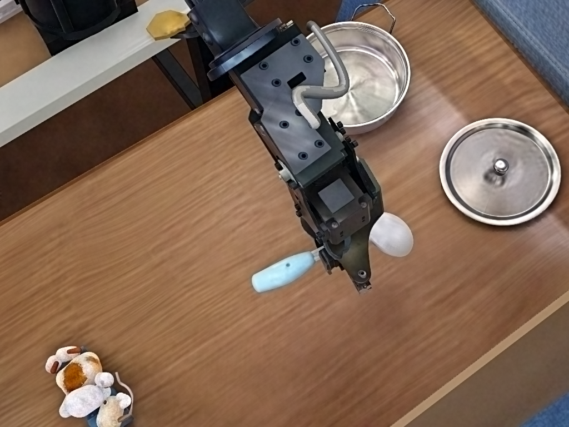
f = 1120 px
In camera coordinates, the silver pot lid near (513, 155) has a depth of 919 millimetres.
The distance of the white toy near (88, 373) from the silver pot lid near (513, 155) is about 384 millimetres.
From the viewpoint of this photo, the spot at (41, 256) is 917 millimetres away.
